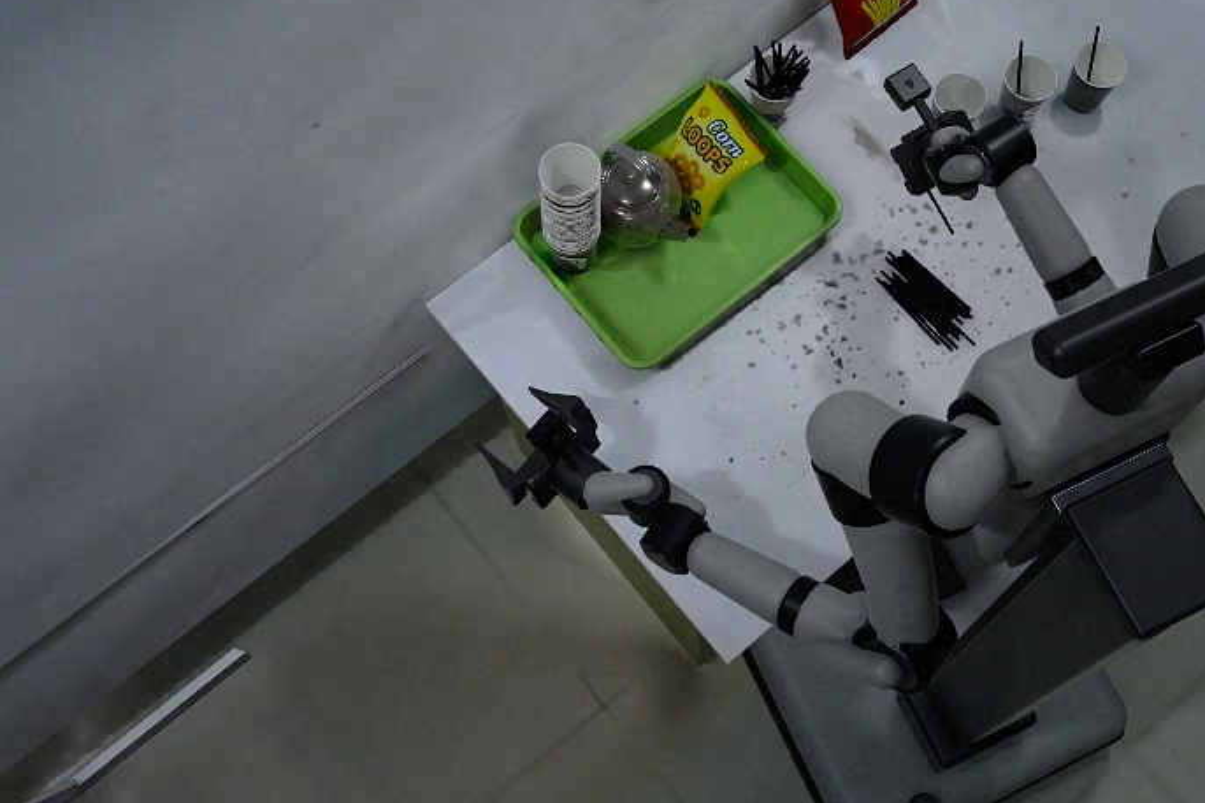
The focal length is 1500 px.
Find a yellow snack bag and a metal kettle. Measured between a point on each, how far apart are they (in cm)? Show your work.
Yellow snack bag: at (703, 134), depth ≈ 194.5 cm
Metal kettle: at (613, 229), depth ≈ 191.2 cm
Difference across the image ≈ 16.9 cm
Depth difference = 194.5 - 191.2 = 3.3 cm
Total distance = √(difference across the image² + depth difference²) = √(16.9² + 3.3²) = 17.2 cm
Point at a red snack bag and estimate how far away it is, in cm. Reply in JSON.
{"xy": [863, 16], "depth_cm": 204.3}
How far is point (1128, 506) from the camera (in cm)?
131.6
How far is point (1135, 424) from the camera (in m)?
1.247
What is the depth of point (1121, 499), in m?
1.318
